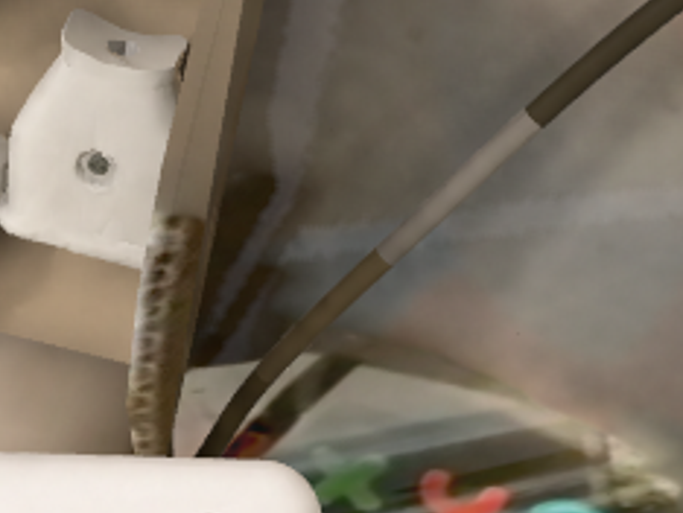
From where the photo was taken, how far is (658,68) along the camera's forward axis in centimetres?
23.6

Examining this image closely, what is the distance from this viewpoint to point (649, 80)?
0.238 m

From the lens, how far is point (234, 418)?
259 millimetres

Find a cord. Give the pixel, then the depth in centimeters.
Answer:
[275,362], 25.0 centimeters

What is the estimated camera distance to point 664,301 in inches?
10.54

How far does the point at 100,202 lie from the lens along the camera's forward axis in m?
0.243

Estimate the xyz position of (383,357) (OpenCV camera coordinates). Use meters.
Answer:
(0.009, 0.021, 0.285)

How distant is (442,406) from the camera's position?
0.959ft

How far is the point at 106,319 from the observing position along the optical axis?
0.925 feet

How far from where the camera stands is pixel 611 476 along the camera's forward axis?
29.9 centimetres

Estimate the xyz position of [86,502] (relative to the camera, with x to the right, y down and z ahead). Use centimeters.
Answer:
(-2.0, 2.0, 10.4)

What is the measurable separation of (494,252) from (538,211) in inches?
0.51
